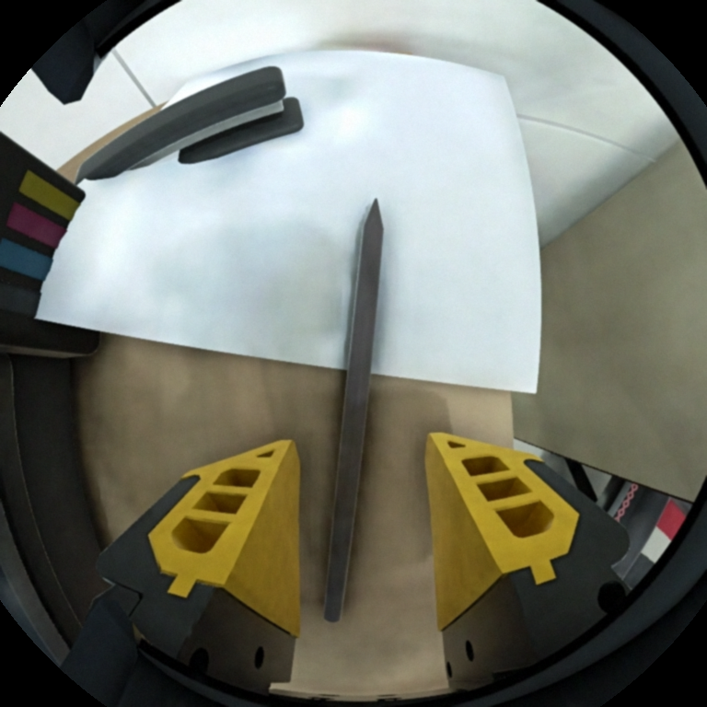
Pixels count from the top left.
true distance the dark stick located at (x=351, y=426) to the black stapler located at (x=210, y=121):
0.144 m.
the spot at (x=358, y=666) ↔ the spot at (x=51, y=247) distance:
0.256 m.
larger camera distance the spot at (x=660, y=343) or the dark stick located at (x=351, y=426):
The spot at (x=660, y=343).
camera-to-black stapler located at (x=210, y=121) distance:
0.094 m.
